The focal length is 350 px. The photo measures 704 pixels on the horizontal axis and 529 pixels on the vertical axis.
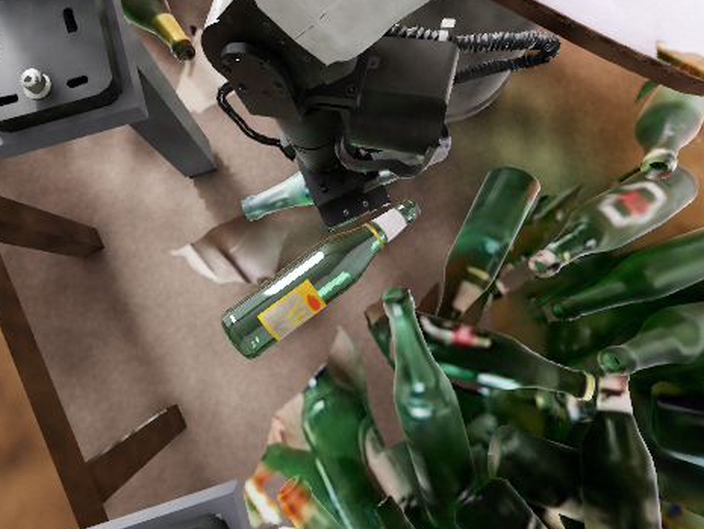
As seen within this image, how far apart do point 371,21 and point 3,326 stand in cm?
30.2

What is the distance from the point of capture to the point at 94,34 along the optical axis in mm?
160

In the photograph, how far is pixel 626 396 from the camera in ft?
1.190

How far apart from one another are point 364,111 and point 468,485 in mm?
340

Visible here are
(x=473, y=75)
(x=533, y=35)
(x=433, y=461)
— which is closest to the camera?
(x=533, y=35)

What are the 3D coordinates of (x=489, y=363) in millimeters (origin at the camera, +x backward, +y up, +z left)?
(-371, -94, -131)

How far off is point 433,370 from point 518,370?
104 millimetres

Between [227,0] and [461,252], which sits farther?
[461,252]

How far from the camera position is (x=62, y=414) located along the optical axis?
24.2 cm

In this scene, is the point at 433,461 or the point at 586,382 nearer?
the point at 433,461

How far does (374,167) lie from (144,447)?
333 millimetres

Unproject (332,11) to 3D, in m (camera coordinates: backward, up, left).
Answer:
(-0.132, 0.100, 0.009)

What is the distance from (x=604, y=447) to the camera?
352 mm

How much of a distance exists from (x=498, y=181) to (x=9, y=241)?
519mm

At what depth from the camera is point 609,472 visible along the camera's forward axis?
344 mm

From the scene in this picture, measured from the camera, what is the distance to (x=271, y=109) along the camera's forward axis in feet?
0.654

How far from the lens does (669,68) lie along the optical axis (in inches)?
8.69

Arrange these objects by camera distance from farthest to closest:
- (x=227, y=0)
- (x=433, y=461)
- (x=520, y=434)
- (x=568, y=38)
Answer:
(x=520, y=434), (x=433, y=461), (x=568, y=38), (x=227, y=0)

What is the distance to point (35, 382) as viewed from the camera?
23.1 cm

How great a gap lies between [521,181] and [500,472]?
12.02 inches

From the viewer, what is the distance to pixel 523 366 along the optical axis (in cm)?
37.0

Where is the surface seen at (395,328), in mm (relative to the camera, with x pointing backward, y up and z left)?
(-306, -51, -33)

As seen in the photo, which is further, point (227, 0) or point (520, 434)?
point (520, 434)
